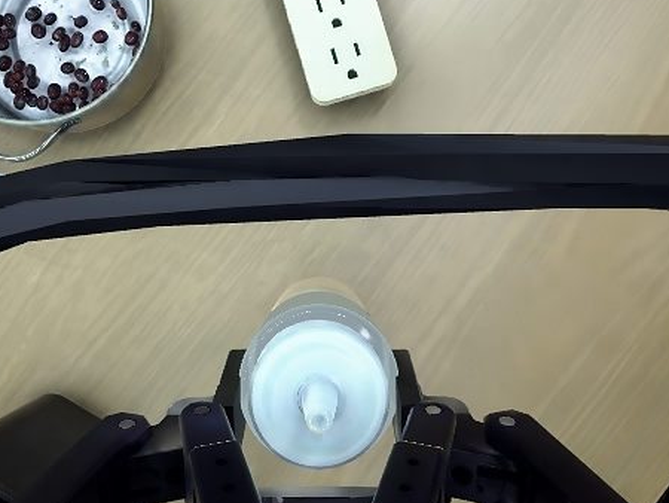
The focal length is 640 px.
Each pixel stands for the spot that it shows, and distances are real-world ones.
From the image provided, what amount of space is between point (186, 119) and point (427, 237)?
0.154 m

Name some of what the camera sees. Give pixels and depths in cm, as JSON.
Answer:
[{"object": "white power strip", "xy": [338, 51], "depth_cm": 33.7}]

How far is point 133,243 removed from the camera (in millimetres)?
363

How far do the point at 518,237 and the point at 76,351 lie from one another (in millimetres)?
260

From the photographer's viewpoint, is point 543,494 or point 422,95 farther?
point 422,95

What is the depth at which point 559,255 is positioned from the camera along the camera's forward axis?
37.1 cm

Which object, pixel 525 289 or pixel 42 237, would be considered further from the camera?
pixel 525 289

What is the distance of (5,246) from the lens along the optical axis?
6.1cm

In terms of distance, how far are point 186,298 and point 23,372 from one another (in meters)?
0.101

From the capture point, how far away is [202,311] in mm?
365

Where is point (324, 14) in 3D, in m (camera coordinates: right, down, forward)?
(-0.005, -0.127, 0.337)

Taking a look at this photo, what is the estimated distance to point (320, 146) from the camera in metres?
0.060

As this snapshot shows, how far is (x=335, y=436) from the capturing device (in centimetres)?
18.1

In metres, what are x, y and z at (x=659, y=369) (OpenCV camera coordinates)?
(0.186, 0.067, 0.375)

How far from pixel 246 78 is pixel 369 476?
0.238 metres

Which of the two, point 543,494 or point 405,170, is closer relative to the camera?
point 405,170

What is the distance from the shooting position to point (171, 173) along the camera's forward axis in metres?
0.061

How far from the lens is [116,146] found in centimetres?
36.1
